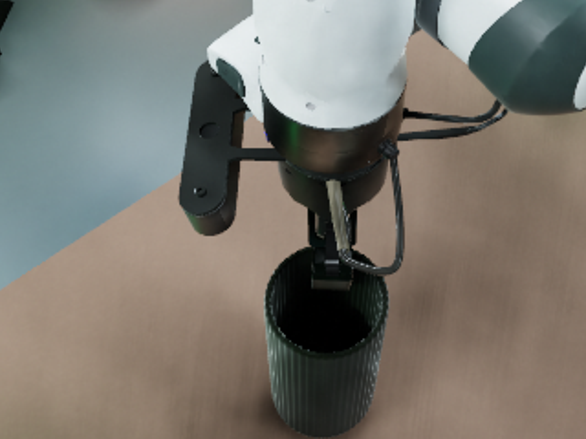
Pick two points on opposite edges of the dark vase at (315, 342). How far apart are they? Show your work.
Real size ≈ 9.2 cm
Edge pixels: (265, 334), (380, 354)
Size in pixels = √((380 − 265)² + (354 − 334)²) = 117 px
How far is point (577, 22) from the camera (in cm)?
45.4
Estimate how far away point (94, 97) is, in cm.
190.7
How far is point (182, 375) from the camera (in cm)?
84.1
